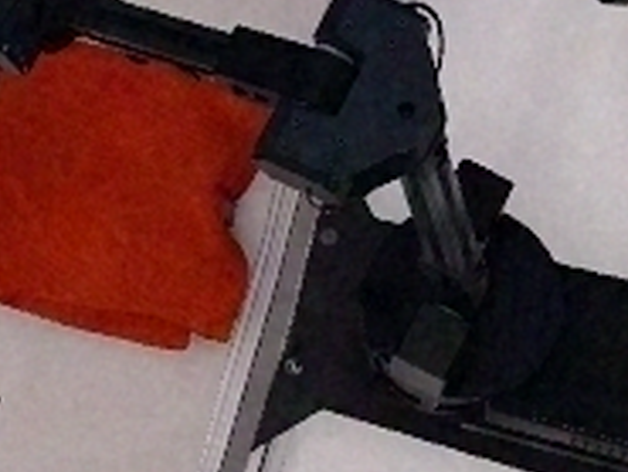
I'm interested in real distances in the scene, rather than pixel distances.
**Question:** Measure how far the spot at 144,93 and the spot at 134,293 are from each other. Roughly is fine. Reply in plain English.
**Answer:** Best guess: 0.1 metres.

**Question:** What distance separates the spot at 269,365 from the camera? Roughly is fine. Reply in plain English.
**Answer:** The camera is 4.0 metres from the spot at 269,365.

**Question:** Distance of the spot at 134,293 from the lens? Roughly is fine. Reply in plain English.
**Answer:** Depth: 3.2 metres.

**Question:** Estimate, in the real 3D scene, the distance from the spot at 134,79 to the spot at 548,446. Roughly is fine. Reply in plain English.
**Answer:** 0.3 metres or so.

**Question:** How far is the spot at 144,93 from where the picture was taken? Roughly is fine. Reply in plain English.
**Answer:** The spot at 144,93 sits about 3.2 metres away.

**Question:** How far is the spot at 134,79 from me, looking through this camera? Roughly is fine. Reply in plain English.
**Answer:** About 3.2 metres.

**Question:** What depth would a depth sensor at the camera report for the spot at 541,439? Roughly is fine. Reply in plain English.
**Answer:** It's about 3.2 metres away.

